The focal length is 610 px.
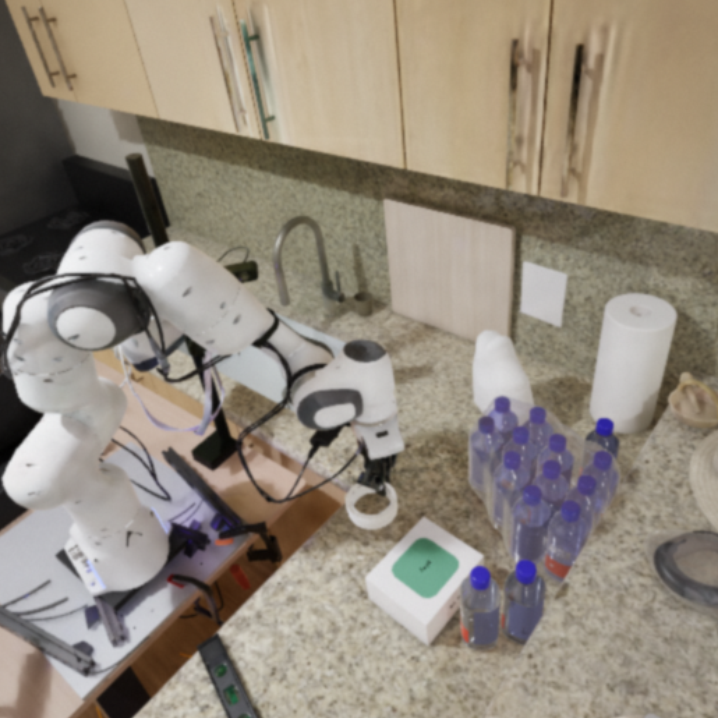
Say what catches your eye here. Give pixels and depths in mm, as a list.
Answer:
- tape (356,515): 1171 mm
- plastic wrapped water bottle pack (545,474): 1063 mm
- wall cupboard door (647,89): 811 mm

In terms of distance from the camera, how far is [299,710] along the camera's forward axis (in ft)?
3.231

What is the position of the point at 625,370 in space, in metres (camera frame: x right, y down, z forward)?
(0.547, 0.022, 1.250)

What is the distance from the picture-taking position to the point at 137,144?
240.5 cm

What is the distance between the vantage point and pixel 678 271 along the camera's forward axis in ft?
4.003

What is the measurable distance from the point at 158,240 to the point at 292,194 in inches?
31.55

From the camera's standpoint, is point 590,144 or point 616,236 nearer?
point 590,144

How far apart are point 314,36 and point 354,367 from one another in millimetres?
634

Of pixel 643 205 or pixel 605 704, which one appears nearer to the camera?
pixel 605 704

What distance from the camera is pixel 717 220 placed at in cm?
84.4

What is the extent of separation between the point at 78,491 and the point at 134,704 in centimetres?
54.6

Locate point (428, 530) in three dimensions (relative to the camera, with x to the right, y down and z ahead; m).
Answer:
(0.129, 0.314, 1.137)

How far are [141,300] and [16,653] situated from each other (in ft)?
2.604

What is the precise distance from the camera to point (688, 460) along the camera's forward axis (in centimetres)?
112.9

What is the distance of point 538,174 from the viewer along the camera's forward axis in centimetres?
98.4

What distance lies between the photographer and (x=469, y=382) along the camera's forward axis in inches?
60.81

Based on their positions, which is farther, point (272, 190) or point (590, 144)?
point (272, 190)

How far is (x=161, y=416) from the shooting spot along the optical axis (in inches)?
64.33
